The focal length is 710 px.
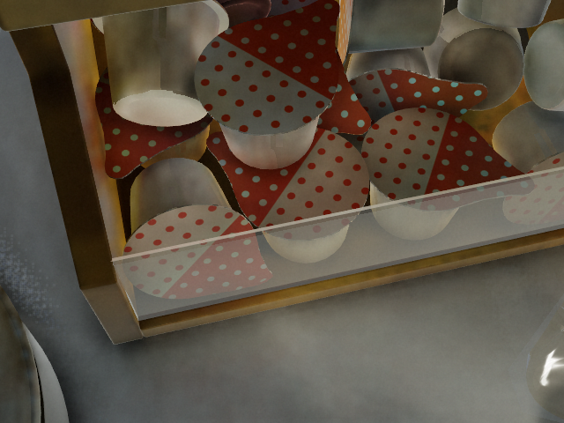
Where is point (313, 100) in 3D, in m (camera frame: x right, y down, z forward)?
(0.007, -0.026, 0.169)

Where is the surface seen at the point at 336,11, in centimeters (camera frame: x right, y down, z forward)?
(1.4, -5.1, 18.2)

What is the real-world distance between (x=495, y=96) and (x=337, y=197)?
0.059 meters

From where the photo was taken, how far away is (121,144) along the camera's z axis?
0.192 m

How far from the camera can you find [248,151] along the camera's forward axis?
7.13 inches

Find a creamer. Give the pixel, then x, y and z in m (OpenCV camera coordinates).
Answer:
[248,81], at (-0.008, -0.031, 0.172)

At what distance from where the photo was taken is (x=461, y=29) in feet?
0.664

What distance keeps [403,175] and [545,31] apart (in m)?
0.057

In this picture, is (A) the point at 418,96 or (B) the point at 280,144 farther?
(A) the point at 418,96

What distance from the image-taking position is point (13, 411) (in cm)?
15.4

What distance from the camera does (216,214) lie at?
7.02 inches

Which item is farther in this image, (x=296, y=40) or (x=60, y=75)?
(x=296, y=40)

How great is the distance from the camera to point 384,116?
7.98 inches

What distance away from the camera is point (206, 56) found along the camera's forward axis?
0.176 meters

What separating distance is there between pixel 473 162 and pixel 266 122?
0.207 feet

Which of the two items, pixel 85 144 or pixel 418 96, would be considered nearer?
pixel 85 144

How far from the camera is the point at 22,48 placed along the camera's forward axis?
0.469 feet

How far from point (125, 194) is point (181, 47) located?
58mm
